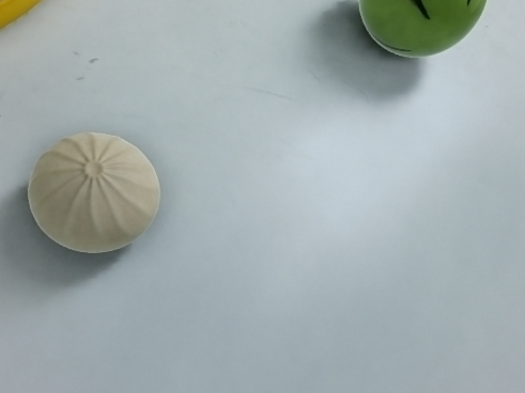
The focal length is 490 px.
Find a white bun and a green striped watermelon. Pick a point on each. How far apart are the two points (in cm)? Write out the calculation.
White bun: pixel (108, 185), depth ~ 18.8 cm
Green striped watermelon: pixel (423, 0), depth ~ 26.6 cm
Difference across the image ~ 17.8 cm
Depth difference = 26.6 - 18.8 = 7.8 cm
Straight-line distance = sqrt(difference across the image**2 + depth difference**2) = sqrt(17.8**2 + 7.8**2) = 19.4 cm
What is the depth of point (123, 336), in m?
0.201
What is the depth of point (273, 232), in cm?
24.1
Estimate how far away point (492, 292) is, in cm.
26.4
